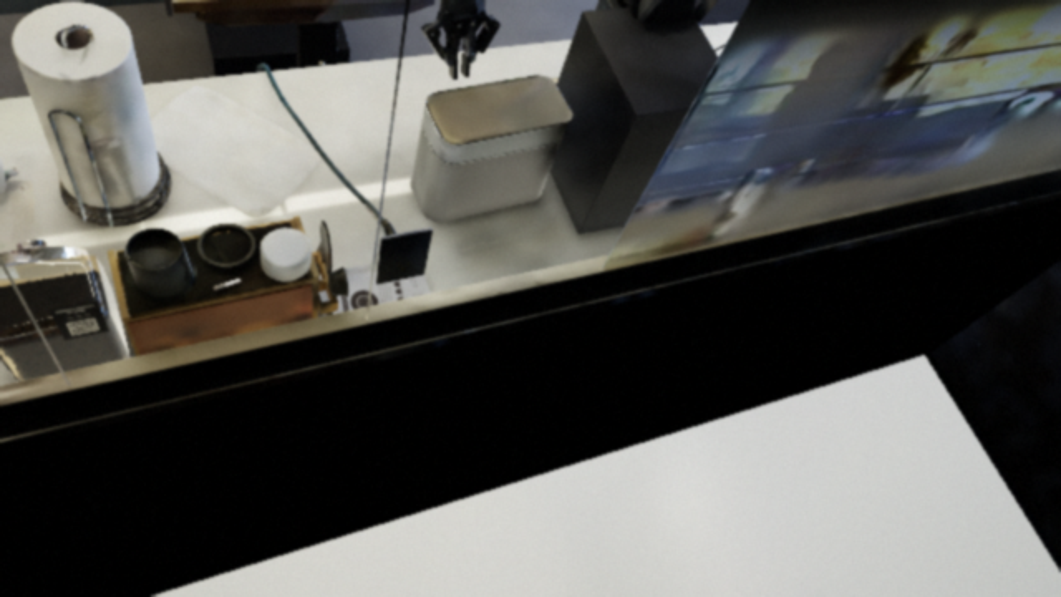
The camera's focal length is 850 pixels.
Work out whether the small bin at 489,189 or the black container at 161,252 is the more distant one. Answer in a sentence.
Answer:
Seen from the camera, of the small bin at 489,189 and the black container at 161,252 the further one is the small bin.
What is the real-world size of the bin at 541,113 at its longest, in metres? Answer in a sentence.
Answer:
From one end to the other, the bin at 541,113 is roughly 0.25m.
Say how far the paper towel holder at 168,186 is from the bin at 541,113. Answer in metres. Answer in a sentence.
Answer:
Measured point to point, the paper towel holder at 168,186 and the bin at 541,113 are 0.63m apart.
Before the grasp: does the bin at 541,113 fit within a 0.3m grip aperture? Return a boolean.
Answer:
True
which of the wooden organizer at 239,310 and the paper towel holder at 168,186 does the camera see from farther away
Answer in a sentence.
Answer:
In terms of distance to the camera, between the wooden organizer at 239,310 and the paper towel holder at 168,186 the larger belongs to the paper towel holder.
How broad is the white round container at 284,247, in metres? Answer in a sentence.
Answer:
The physical width of the white round container at 284,247 comes out to 0.07m.
